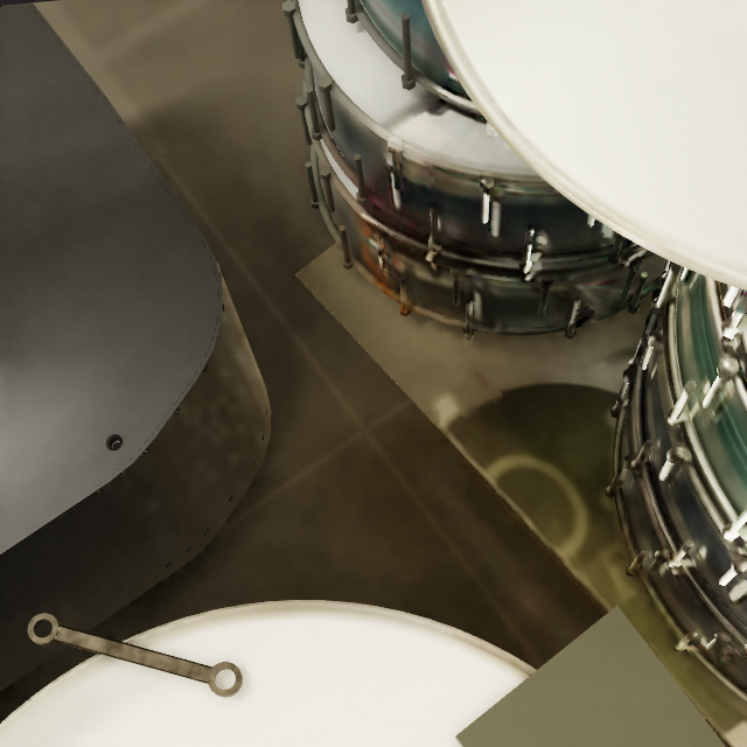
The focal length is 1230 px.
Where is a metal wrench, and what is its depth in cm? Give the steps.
Pixel: (145, 658)
Edges: (28, 626), (242, 684)
Span in pixels = √((242 - 28)² + (684 - 626)²) = 222 px
Real span ≈ 14.5 cm
Distance from the camera = focal length · real span / span in pixels = 1230 · 14.5 / 222 = 80.3 cm
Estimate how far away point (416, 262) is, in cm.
124.5
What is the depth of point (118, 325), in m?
0.956
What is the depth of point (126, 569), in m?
1.083
